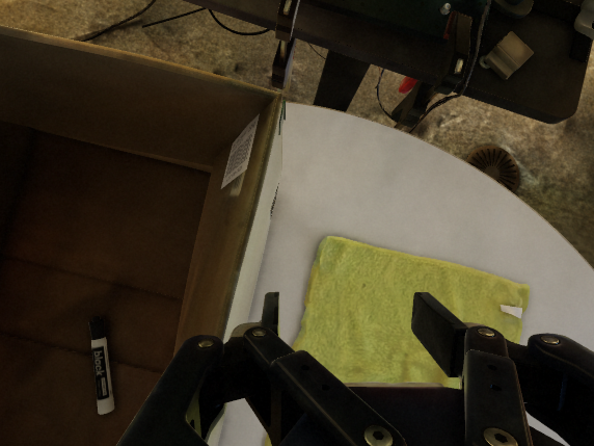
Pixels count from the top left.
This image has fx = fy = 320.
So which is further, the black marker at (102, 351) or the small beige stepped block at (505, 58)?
the small beige stepped block

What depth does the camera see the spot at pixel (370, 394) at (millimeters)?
87 mm

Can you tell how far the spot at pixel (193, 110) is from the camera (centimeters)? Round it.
25 cm

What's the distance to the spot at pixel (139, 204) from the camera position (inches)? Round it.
17 in

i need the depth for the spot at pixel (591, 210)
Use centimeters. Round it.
129 cm

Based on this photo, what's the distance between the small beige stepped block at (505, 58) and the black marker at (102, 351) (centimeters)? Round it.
66 cm

